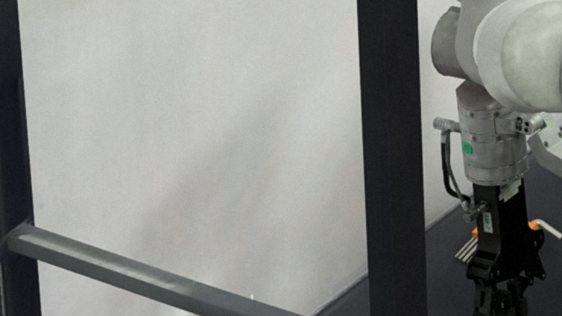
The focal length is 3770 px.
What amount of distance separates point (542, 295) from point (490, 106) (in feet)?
0.897

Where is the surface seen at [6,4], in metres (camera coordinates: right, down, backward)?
(-0.211, -0.118, -2.899)

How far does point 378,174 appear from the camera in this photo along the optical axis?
8.843 ft

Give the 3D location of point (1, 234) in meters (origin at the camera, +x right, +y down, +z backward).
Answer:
(-0.219, 0.060, -2.968)

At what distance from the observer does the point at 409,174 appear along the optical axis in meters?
2.710

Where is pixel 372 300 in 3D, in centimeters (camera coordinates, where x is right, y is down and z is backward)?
(6.7, 10.4, -275.2)

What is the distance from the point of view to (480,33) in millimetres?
3027

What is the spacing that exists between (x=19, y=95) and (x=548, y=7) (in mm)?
417

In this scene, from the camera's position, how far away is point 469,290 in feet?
11.387

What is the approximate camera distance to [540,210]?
359.8 centimetres

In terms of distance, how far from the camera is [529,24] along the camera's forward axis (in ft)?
9.530

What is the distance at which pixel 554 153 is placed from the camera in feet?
10.635

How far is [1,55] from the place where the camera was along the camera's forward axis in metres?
2.910

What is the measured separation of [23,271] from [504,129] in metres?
0.487

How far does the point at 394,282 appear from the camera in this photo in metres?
2.731
